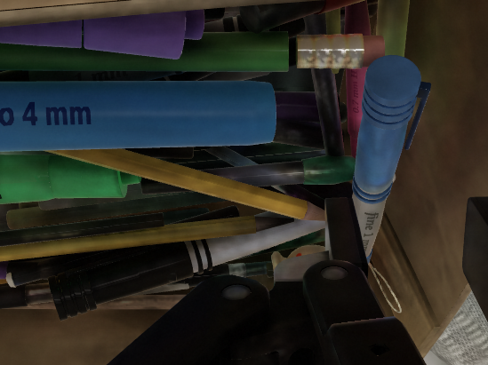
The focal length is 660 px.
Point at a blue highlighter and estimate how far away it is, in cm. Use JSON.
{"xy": [69, 123], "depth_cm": 16.1}
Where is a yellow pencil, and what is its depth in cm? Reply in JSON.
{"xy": [229, 187], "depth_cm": 22.3}
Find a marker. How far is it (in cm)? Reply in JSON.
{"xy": [383, 88], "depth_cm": 15.8}
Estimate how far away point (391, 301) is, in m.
0.296
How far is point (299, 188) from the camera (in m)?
0.246
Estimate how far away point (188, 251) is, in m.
0.260
